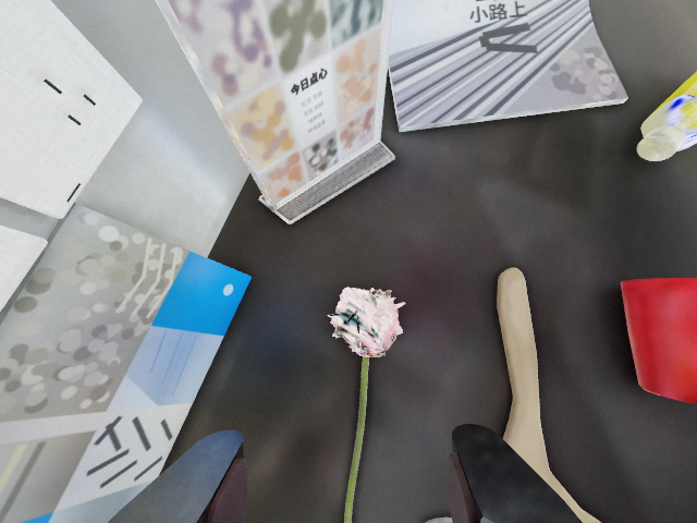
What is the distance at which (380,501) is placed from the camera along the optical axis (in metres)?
0.230

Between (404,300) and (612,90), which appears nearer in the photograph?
(404,300)

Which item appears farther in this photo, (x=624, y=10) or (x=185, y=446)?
(x=624, y=10)

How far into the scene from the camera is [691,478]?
0.719 ft

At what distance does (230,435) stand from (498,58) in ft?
1.586

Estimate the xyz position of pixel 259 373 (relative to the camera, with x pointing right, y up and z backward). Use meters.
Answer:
(-0.084, -0.109, -0.264)

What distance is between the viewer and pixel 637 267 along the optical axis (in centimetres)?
27.0

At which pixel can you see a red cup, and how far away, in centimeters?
[680, 366], 19.9 centimeters

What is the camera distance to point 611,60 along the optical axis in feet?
1.127

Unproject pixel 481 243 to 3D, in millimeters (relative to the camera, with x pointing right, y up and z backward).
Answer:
(150, 20, -286)

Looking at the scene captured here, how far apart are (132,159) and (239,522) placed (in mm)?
218

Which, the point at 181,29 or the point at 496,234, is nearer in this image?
the point at 181,29

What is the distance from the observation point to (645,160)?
0.302 meters

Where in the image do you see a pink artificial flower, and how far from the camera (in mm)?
(377,330), 217 mm

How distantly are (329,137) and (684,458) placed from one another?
0.441 m

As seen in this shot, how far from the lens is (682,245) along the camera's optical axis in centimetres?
27.3

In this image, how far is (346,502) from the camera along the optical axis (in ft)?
0.745

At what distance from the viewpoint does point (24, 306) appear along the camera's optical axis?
0.512 ft

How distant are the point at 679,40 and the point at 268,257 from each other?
635mm
